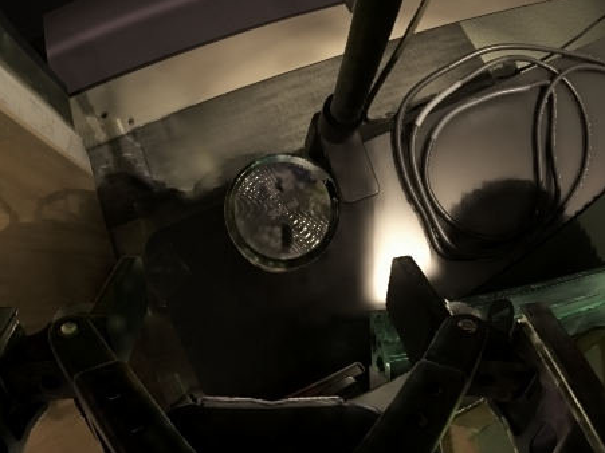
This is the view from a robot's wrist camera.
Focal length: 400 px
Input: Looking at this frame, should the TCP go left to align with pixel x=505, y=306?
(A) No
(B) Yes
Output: (A)
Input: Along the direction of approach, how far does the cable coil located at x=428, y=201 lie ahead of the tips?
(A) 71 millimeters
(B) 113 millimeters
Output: (B)
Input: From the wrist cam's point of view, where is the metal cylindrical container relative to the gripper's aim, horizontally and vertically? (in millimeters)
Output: right 4 millimeters, up 1 millimeter
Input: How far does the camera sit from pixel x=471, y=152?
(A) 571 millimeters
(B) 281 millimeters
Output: (B)
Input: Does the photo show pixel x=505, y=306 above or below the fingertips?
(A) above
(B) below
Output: (B)
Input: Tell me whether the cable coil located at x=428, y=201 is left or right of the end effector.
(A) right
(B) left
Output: (A)
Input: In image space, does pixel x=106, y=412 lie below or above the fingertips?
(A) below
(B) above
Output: (A)
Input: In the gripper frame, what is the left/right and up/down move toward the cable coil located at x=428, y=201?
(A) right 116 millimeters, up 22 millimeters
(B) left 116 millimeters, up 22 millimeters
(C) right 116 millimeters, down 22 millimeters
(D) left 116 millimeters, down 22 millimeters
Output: (C)
